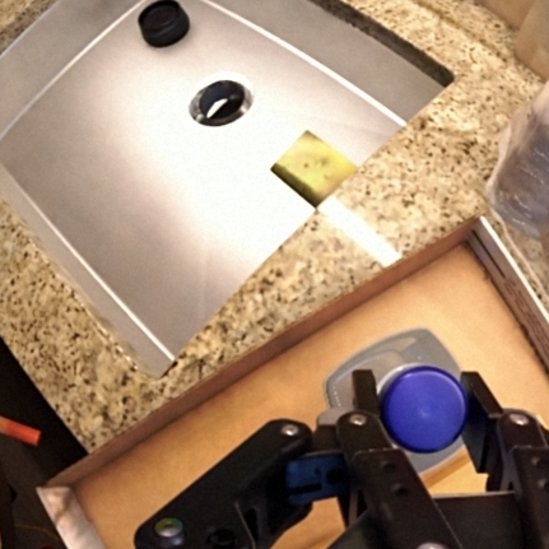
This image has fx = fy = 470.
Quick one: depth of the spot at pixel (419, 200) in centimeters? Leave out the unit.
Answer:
36.2
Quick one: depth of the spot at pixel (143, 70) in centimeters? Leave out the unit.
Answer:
61.6
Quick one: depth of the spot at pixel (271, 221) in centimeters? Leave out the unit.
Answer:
52.7
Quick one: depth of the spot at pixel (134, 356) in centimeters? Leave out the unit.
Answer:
38.2
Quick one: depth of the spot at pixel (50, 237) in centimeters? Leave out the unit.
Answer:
53.0
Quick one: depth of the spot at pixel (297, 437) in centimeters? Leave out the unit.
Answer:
11.2
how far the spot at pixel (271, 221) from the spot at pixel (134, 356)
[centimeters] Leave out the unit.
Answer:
22.5
